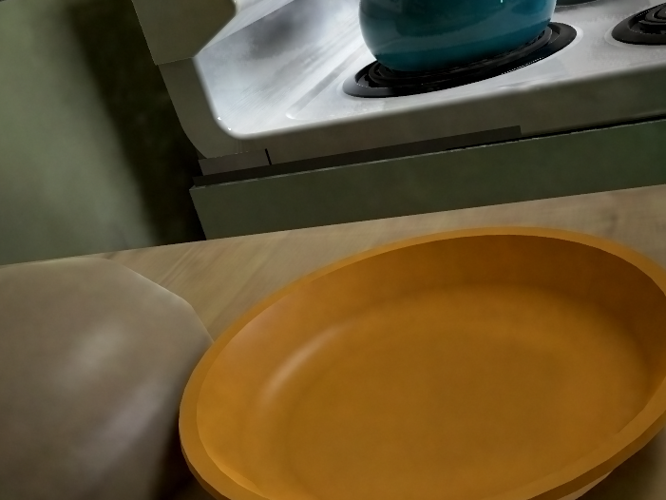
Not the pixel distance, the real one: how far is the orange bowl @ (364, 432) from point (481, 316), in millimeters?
82 millimeters

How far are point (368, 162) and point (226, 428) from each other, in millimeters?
452 millimeters

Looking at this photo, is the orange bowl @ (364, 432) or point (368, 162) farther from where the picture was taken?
point (368, 162)

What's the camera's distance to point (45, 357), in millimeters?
281 millimeters

